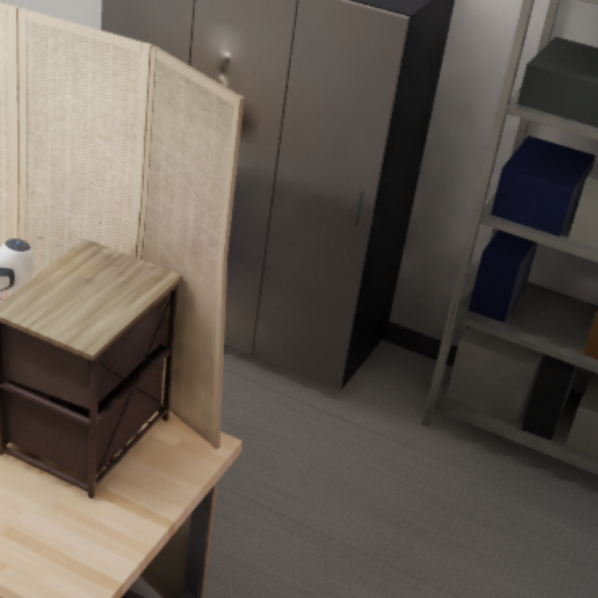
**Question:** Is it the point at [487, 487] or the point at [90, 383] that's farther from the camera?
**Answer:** I'd go with the point at [487, 487].

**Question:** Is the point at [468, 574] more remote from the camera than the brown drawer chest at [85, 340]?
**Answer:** yes

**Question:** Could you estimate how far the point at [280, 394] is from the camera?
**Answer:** Its depth is about 4.58 m.

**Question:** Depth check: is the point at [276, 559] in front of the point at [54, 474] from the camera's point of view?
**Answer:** no

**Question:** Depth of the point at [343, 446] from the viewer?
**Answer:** 4.37 m or so.

